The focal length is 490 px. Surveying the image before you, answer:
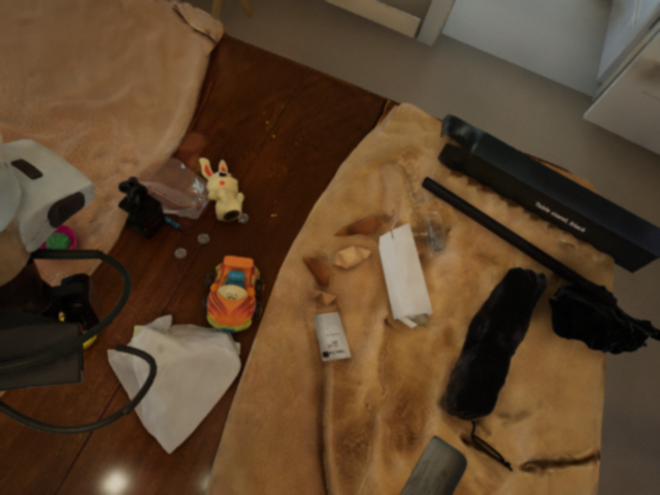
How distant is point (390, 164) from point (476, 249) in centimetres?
24.8

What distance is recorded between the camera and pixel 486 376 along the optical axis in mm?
796

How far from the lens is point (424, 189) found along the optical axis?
3.353ft

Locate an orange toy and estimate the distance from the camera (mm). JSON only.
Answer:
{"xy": [235, 295], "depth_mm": 789}

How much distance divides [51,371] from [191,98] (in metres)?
0.836

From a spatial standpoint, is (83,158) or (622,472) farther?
(622,472)

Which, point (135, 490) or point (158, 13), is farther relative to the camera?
point (158, 13)

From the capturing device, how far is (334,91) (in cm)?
112.1

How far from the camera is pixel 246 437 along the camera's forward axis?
0.749 m

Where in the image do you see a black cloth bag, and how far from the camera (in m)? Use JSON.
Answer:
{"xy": [491, 365], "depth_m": 0.806}

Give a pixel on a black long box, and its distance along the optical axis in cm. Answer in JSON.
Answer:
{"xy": [538, 189], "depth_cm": 98.4}

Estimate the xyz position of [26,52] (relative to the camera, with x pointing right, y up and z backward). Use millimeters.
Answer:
(-634, 408, -1014)

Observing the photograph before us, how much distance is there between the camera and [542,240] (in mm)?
1007

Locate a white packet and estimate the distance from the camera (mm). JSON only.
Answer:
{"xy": [326, 323], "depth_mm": 840}

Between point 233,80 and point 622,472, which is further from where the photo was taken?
point 622,472

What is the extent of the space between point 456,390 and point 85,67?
0.970 meters

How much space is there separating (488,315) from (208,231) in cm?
52.4

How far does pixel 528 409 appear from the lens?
2.757ft

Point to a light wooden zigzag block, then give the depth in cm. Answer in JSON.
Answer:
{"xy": [356, 254], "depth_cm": 90.5}

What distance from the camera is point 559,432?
32.76 inches

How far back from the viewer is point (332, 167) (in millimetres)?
1020

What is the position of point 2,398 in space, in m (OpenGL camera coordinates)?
(-0.488, -0.225, -0.724)

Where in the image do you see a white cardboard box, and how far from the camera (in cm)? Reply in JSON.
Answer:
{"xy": [407, 279], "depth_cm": 85.3}
